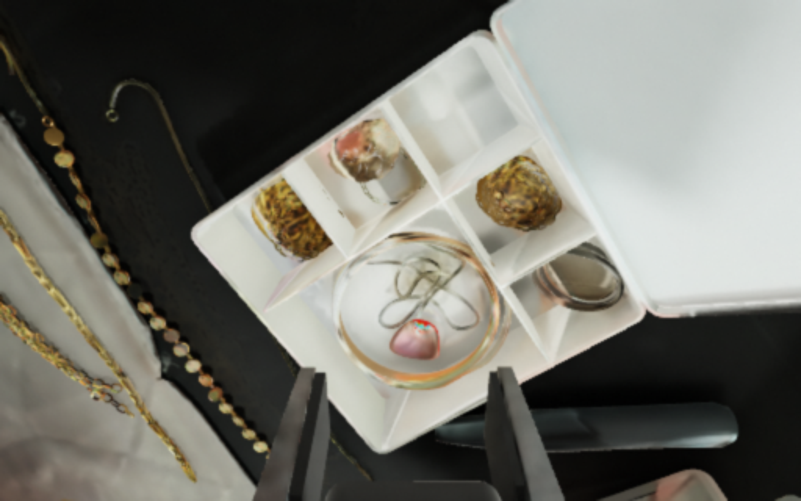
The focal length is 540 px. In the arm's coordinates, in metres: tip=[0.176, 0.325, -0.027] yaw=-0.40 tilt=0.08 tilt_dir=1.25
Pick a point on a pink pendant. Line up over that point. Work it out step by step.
Pink pendant: pixel (415, 337)
Where the gripper would land: (405, 300)
Offset right in the image ≈ 0.004 m
Offset up in the image ≈ -0.014 m
Image right, in the arm's axes = (cos(yaw), sin(yaw)) = (cos(-0.40), sin(-0.40)) = (0.921, -0.389)
Image up, in the arm's axes = (-sin(yaw), cos(yaw)) = (0.389, 0.921)
Move = offset right * image right + offset up * image up = 0.004 * (0.921, -0.389) + (-0.014) * (0.389, 0.921) = (-0.002, -0.014) m
Target = tip + move = (0.176, 0.325) + (-0.002, -0.014) = (0.174, 0.311) m
Length of the move = sqrt((-0.002)^2 + (-0.014)^2) = 0.014 m
Lined up before the move (within 0.02 m)? 0.014 < 0.02, so yes
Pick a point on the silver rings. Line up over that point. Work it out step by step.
Silver rings: pixel (595, 281)
Where the gripper would land: (405, 300)
Offset right in the image ≈ 0.069 m
Offset up in the image ≈ 0.014 m
Image right, in the arm's axes = (cos(yaw), sin(yaw)) = (cos(-0.40), sin(-0.40)) = (0.921, -0.389)
Image up, in the arm's axes = (-sin(yaw), cos(yaw)) = (0.389, 0.921)
Move = offset right * image right + offset up * image up = 0.069 * (0.921, -0.389) + 0.014 * (0.389, 0.921) = (0.069, -0.014) m
Target = tip + move = (0.176, 0.325) + (0.069, -0.014) = (0.245, 0.311) m
Length of the move = sqrt(0.069^2 + (-0.014)^2) = 0.070 m
Lined up before the move (within 0.02 m)? 0.070 >= 0.02, so no
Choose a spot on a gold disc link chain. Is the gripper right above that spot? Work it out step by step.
Gold disc link chain: pixel (111, 259)
Where the gripper would land: (405, 300)
Offset right in the image ≈ -0.113 m
Offset up in the image ≈ 0.018 m
Image right, in the arm's axes = (cos(yaw), sin(yaw)) = (cos(-0.40), sin(-0.40)) = (0.921, -0.389)
Image up, in the arm's axes = (-sin(yaw), cos(yaw)) = (0.389, 0.921)
Move = offset right * image right + offset up * image up = -0.113 * (0.921, -0.389) + 0.018 * (0.389, 0.921) = (-0.097, 0.061) m
Target = tip + move = (0.176, 0.325) + (-0.097, 0.061) = (0.079, 0.386) m
Length of the move = sqrt((-0.097)^2 + 0.061^2) = 0.115 m
Lined up (within 0.02 m)? 0.115 >= 0.02, so no
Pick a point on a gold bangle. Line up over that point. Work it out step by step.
Gold bangle: pixel (432, 384)
Where the gripper would land: (405, 300)
Offset right in the image ≈ 0.010 m
Offset up in the image ≈ -0.032 m
Image right, in the arm's axes = (cos(yaw), sin(yaw)) = (cos(-0.40), sin(-0.40)) = (0.921, -0.389)
Image up, in the arm's axes = (-sin(yaw), cos(yaw)) = (0.389, 0.921)
Move = offset right * image right + offset up * image up = 0.010 * (0.921, -0.389) + (-0.032) * (0.389, 0.921) = (-0.003, -0.033) m
Target = tip + move = (0.176, 0.325) + (-0.003, -0.033) = (0.173, 0.292) m
Length of the move = sqrt((-0.003)^2 + (-0.033)^2) = 0.033 m
Lined up before the move (within 0.02 m)? 0.033 >= 0.02, so no
